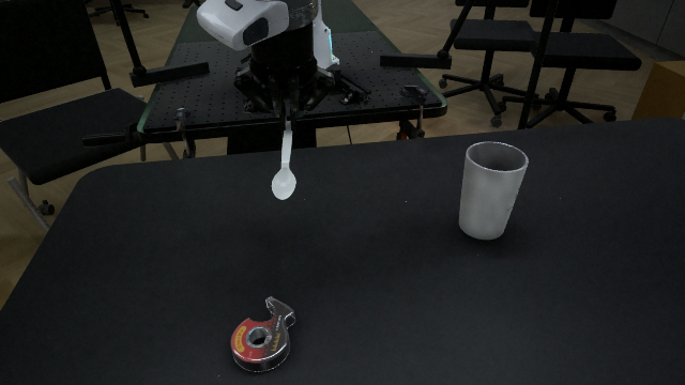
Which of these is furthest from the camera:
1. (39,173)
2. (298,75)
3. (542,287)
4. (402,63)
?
(39,173)

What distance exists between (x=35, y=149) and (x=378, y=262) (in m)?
1.422

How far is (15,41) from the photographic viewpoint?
161.2cm

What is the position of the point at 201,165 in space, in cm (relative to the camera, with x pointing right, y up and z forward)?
(-27.3, 5.3, 84.9)

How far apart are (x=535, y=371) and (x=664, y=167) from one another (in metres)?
0.576

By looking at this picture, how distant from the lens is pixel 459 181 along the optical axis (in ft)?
2.611

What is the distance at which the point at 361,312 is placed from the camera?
0.555m

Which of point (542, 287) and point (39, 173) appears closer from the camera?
point (542, 287)

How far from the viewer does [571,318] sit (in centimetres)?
54.5

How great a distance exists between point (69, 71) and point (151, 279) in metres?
1.572

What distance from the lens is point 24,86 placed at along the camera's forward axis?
1686 millimetres

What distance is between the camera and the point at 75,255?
64.6 cm

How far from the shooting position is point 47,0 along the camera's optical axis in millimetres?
1636

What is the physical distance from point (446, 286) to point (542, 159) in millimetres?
409

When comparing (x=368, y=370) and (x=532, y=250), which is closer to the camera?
(x=368, y=370)

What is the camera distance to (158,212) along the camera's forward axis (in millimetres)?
728

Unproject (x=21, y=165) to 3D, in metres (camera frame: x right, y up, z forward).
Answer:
(-1.040, 0.089, 1.421)

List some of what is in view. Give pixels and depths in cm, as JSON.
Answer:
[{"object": "white mug", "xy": [486, 195], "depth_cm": 61.3}]
